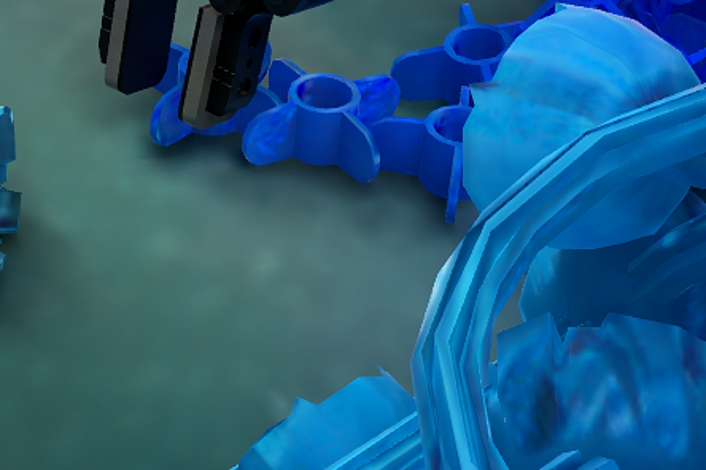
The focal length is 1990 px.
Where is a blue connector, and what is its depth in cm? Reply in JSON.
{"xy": [334, 129], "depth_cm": 59.7}
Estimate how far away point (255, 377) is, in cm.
52.8
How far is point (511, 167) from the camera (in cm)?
36.5
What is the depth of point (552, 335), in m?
0.361
